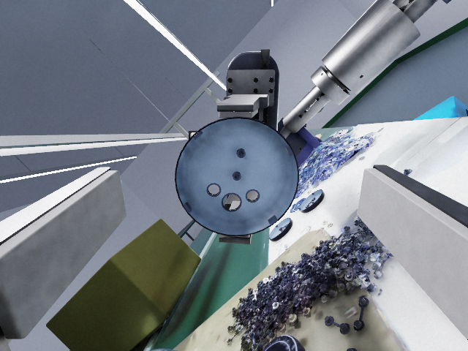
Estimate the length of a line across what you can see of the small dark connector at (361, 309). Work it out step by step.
True size ≈ 3.1 cm
Edges: (358, 331), (364, 297)
Apparent size = √((364 - 358)² + (331 - 297)²) = 35 px
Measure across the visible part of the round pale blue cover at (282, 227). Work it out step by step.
True size ≈ 6.3 cm
Edges: (270, 240), (291, 219)
Apparent size = √((291 - 270)² + (240 - 219)²) = 30 px
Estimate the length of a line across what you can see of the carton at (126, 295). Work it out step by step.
True size ≈ 19.8 cm
Edges: (100, 269), (157, 326)
Apparent size = √((157 - 100)² + (326 - 269)²) = 81 px
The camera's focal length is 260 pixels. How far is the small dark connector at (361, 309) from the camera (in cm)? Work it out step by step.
Depth = focal length × true size / apparent size = 260 × 3.1 / 35 = 23.0 cm
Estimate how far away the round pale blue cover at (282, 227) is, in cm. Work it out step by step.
Depth = focal length × true size / apparent size = 260 × 6.3 / 30 = 54.6 cm
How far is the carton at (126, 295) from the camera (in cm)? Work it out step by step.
Depth = focal length × true size / apparent size = 260 × 19.8 / 81 = 63.6 cm
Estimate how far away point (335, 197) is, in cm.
50.0
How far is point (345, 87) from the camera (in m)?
0.364
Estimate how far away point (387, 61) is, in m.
0.335
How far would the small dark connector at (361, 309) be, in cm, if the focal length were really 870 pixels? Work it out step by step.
Depth = focal length × true size / apparent size = 870 × 3.1 / 35 = 77.1 cm
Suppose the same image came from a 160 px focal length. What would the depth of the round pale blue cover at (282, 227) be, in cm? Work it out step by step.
Depth = focal length × true size / apparent size = 160 × 6.3 / 30 = 33.6 cm
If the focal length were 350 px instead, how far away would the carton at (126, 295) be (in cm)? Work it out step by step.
Depth = focal length × true size / apparent size = 350 × 19.8 / 81 = 85.6 cm
